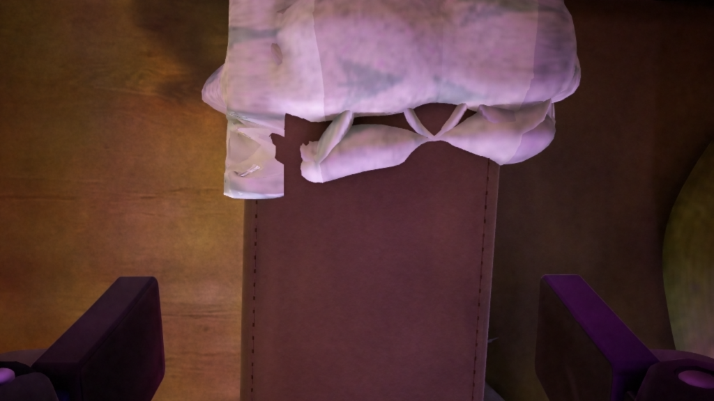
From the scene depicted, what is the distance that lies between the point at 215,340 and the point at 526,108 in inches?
32.86

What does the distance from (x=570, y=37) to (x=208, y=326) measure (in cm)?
84.4

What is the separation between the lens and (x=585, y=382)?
0.099 meters

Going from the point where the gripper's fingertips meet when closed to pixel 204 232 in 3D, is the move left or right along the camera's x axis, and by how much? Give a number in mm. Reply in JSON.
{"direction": "left", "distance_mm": 229}

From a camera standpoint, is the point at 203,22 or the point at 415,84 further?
the point at 203,22

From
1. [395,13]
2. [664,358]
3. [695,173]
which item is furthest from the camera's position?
[695,173]

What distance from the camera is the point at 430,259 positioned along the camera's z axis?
25.0 cm

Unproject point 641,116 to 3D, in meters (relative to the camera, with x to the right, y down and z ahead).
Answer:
(0.213, -0.063, 0.482)

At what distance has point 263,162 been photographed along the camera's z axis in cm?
24.9

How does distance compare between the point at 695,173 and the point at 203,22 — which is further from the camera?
the point at 203,22

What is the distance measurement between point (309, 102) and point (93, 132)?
2.659ft

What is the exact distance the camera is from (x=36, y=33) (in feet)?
3.080

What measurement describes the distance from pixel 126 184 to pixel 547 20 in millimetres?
837

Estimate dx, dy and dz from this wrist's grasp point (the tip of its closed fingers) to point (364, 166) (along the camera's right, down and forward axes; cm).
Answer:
(0.4, -3.5, 11.0)

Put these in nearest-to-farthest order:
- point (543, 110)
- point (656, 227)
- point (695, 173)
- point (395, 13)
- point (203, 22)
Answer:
point (395, 13) → point (543, 110) → point (695, 173) → point (656, 227) → point (203, 22)

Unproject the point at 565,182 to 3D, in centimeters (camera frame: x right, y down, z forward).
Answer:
(15.9, -1.4, 49.0)

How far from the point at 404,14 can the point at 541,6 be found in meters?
0.054

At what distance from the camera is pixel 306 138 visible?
246mm

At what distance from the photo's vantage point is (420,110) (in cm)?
24.3

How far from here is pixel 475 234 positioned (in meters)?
0.249

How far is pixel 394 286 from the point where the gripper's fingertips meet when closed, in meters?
0.119

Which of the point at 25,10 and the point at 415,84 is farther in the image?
the point at 25,10

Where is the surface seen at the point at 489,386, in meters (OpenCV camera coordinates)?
(0.103, 0.146, 0.503)

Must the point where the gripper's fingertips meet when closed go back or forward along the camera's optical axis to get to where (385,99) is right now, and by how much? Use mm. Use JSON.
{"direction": "forward", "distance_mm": 99}

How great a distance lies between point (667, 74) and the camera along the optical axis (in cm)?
48.0

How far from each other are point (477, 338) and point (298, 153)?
0.102 m

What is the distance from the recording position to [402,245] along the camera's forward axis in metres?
0.249
